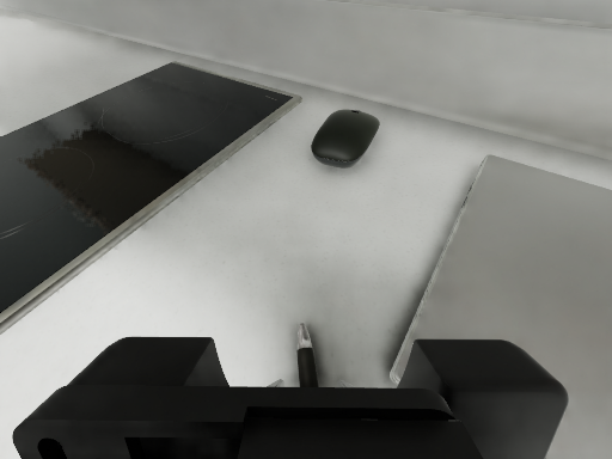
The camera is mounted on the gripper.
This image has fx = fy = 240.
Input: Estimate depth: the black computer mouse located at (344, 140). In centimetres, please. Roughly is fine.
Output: 25 cm.
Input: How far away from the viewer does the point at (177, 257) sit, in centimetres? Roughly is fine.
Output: 21 cm.
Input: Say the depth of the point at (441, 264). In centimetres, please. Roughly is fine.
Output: 17 cm.
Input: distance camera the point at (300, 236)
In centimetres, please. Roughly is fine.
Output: 22 cm.
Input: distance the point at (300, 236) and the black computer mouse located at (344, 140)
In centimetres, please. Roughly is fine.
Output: 11 cm.
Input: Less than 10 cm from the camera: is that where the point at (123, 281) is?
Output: No.
